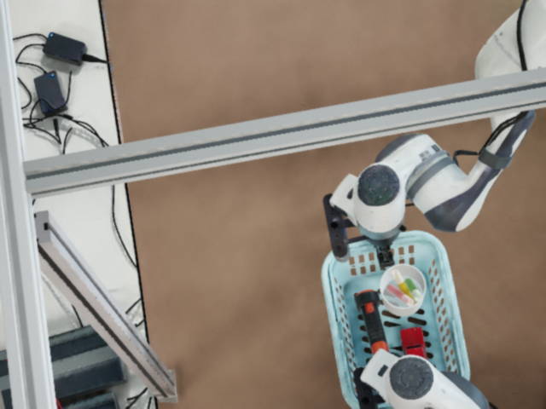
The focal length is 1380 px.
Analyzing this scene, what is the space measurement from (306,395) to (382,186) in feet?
2.04

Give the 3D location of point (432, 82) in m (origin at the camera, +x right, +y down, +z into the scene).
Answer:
(0.331, -0.254, 2.863)

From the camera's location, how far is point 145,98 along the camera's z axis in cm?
290.3

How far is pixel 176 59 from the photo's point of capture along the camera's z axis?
2.92m

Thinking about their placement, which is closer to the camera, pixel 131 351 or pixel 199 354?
pixel 131 351

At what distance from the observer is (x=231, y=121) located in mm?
2874

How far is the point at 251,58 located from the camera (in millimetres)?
2910

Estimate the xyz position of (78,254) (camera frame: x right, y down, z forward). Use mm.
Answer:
(-248, 64, 1761)

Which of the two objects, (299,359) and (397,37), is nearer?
(299,359)

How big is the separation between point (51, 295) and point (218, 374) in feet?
1.25

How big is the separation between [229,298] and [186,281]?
9.4cm

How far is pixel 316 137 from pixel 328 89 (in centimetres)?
133.7

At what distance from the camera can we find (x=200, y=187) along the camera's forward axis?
283.8 cm

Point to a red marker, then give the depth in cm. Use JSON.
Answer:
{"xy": [392, 288], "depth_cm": 268.5}

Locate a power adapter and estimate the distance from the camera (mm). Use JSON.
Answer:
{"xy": [49, 92], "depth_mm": 2894}

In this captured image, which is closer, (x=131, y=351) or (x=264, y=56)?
(x=131, y=351)

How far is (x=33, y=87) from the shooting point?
9.622 ft

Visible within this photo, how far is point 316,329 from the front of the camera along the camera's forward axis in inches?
107.78

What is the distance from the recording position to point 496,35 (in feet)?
7.21
